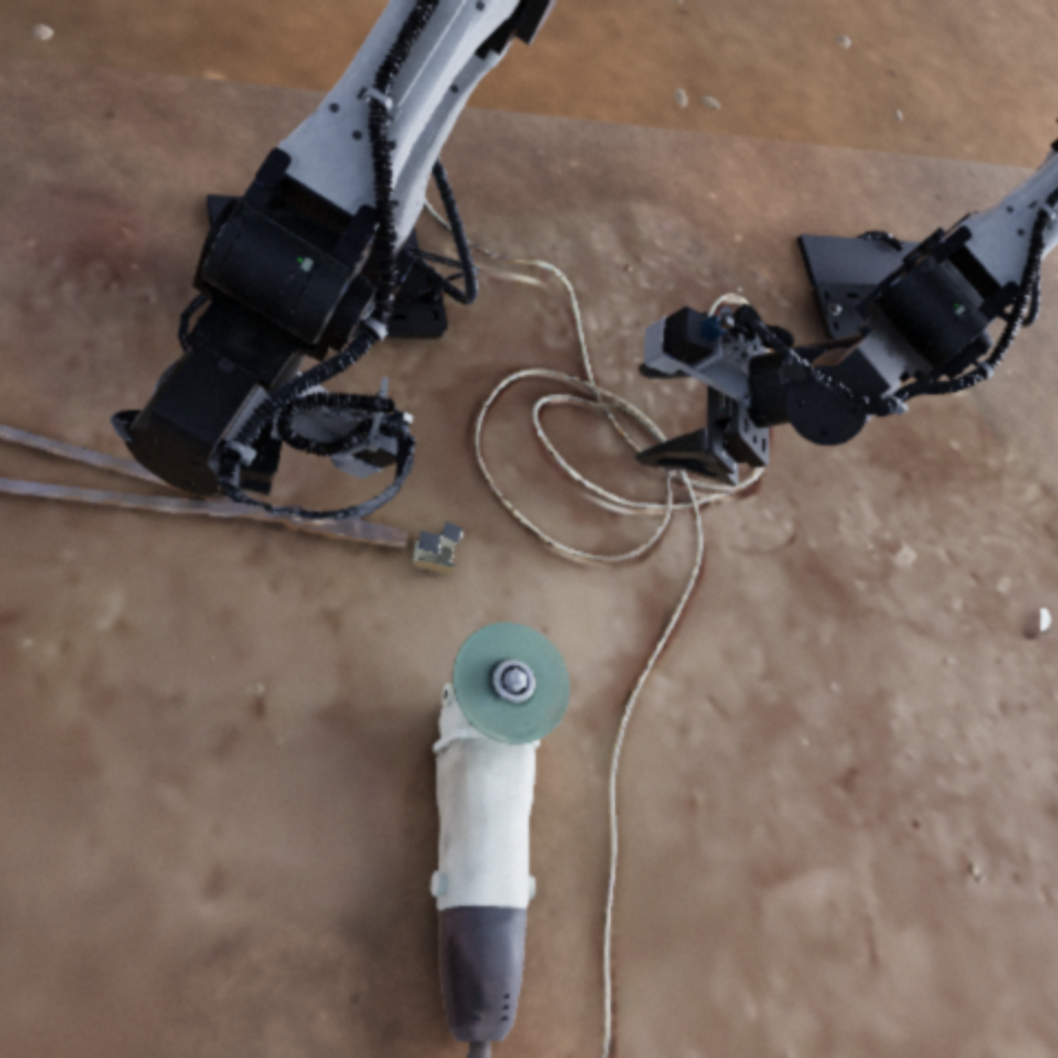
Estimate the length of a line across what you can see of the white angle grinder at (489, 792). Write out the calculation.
Actual span ≈ 28.6 cm
Opposite edges: (449, 1029), (518, 624)
Apparent span = √((518 − 449)² + (1029 − 624)²) = 411 px
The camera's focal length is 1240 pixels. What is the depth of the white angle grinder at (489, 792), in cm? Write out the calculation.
Distance from the camera = focal length × actual span / apparent span = 1240 × 28.6 / 411 = 86.3 cm
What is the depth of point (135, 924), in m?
0.822
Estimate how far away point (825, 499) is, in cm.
121.1
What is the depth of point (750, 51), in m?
1.415
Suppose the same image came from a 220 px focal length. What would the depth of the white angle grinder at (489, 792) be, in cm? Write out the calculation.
Distance from the camera = focal length × actual span / apparent span = 220 × 28.6 / 411 = 15.3 cm
